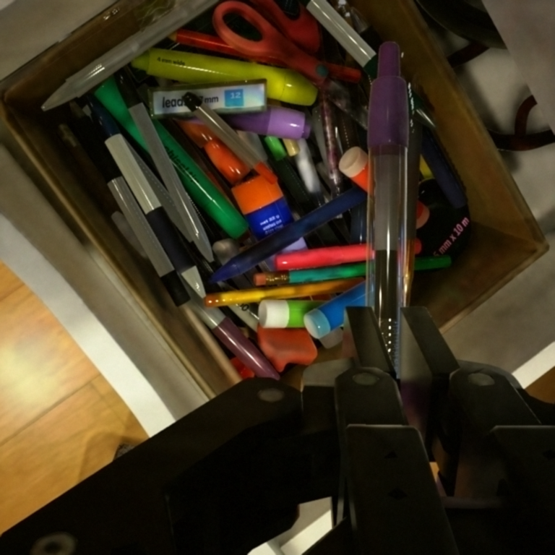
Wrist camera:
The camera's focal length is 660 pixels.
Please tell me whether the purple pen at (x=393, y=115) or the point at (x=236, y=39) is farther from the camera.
the point at (x=236, y=39)
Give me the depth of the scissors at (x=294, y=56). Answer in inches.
around 14.4 in
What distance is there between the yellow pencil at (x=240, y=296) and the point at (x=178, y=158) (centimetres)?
around 8.6 cm
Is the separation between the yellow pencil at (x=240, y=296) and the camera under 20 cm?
no
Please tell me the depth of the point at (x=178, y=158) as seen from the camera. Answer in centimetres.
around 37.7 cm
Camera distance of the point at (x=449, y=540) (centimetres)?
around 8.0 cm
